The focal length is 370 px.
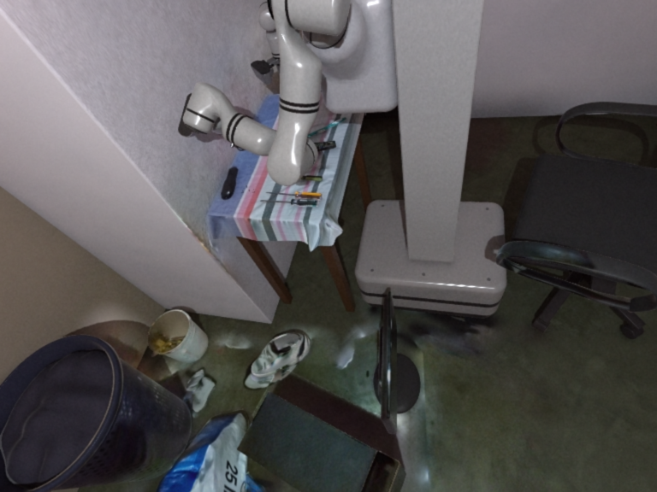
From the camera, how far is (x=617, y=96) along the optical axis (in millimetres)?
1842

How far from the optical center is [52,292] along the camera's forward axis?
4.227 ft

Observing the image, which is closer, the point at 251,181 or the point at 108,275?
the point at 251,181

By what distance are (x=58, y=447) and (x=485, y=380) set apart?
1343 millimetres

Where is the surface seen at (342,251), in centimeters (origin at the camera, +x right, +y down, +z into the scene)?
(6.8, 2.7, 179.4)

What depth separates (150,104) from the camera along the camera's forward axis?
91.1 centimetres

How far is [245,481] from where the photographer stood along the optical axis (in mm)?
1302

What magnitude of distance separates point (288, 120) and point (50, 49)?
1.513 feet

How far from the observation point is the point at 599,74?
1774 mm

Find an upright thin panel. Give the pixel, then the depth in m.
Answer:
(400,385), 1.376 m

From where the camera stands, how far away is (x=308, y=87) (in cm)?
61.0

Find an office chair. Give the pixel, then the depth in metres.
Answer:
(560, 203), 1.187 metres

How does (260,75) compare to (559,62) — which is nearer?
(260,75)

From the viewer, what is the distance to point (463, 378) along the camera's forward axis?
136.7 centimetres

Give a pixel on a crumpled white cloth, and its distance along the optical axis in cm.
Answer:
(196, 395), 151.5 cm

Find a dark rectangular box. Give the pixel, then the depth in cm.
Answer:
(279, 430), 102.9 cm

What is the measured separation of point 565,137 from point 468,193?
1.960 ft

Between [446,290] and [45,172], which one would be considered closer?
[45,172]

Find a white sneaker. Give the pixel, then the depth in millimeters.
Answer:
[271, 357], 1447 millimeters

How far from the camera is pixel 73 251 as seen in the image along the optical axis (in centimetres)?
135.3

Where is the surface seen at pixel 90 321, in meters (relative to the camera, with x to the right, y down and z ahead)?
(-0.919, 0.292, 1.436)

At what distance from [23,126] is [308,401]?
1.220 meters
